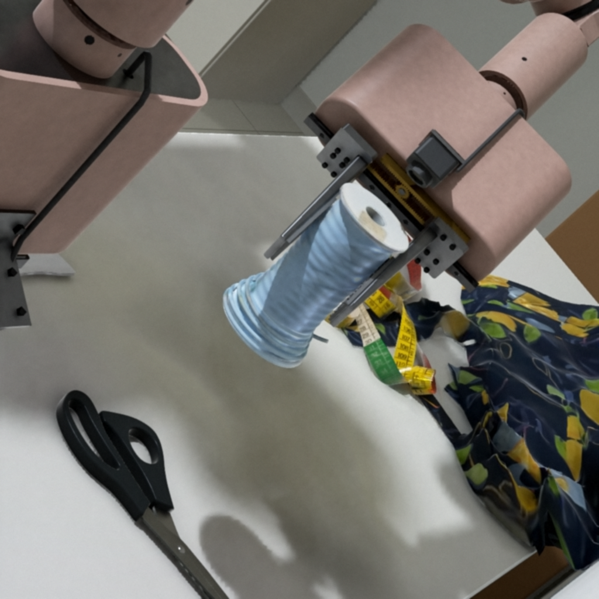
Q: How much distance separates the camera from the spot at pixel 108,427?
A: About 98.6 cm from the camera.
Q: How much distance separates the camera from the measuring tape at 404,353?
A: About 139.6 cm from the camera.
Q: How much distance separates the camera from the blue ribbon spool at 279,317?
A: About 89.6 cm from the camera.
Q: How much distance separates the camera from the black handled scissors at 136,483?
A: About 96.2 cm from the camera.
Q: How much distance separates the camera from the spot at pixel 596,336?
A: About 166.9 cm from the camera.
